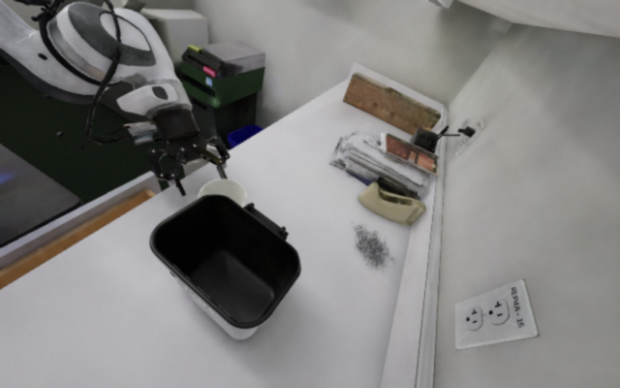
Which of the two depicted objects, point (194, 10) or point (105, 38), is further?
point (194, 10)

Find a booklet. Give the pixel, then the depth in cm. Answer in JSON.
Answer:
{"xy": [425, 157], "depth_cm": 74.3}

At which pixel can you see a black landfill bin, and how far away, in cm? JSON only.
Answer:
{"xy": [250, 262], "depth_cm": 43.2}

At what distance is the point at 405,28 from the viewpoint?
1.137 m

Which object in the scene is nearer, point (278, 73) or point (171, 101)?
point (171, 101)

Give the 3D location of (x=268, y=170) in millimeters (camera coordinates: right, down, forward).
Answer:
(-125, -72, 652)

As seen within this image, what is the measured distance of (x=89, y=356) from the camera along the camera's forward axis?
1.008 ft

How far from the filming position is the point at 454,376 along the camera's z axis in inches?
11.35

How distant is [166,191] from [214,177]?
11.6 centimetres

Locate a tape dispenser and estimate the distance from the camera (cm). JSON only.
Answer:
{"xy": [412, 215], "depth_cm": 62.4}

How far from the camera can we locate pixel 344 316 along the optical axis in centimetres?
43.5

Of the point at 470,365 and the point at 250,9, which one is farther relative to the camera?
the point at 250,9

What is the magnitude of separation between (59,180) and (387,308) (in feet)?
6.377

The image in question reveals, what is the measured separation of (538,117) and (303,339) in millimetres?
626

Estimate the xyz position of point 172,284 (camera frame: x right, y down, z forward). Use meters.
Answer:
(-0.250, 0.165, 0.392)

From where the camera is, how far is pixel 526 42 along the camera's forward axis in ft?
2.287

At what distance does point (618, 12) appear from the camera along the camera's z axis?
222mm

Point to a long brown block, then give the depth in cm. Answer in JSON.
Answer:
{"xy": [397, 116], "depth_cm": 107.0}

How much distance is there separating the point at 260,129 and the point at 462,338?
5.539 feet

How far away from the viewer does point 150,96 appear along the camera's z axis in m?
0.362

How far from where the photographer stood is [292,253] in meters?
0.327
